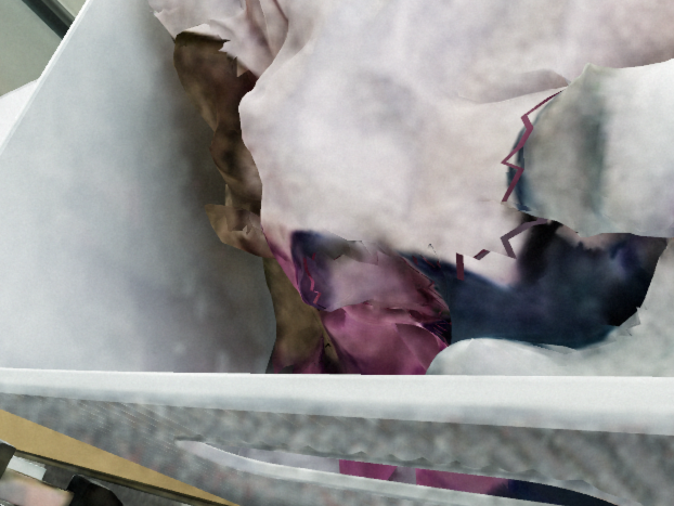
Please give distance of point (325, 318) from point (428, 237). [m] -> 0.090 m
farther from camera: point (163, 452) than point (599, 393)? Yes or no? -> yes
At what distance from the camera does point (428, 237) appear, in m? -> 0.147 m
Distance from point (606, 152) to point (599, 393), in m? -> 0.066 m
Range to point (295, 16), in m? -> 0.175 m
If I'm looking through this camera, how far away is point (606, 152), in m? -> 0.121 m
